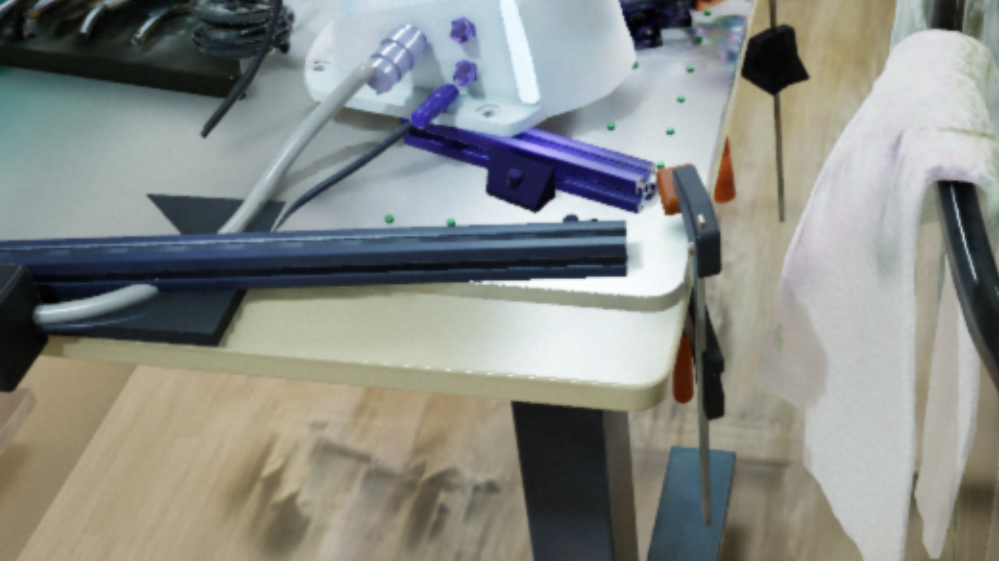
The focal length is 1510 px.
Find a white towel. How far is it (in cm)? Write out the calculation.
Location: (838, 329)
Edge pixels: (823, 489), (954, 31)
Apparent span = √((954 - 823)² + (489 - 31)²) = 476 px
Physical span ≈ 32.6 cm
Distance = focal length · physical span / apparent span = 1510 · 32.6 / 476 = 103.4 cm
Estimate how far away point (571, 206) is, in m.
0.955
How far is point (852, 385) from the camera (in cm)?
101.3
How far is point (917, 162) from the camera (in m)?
0.868
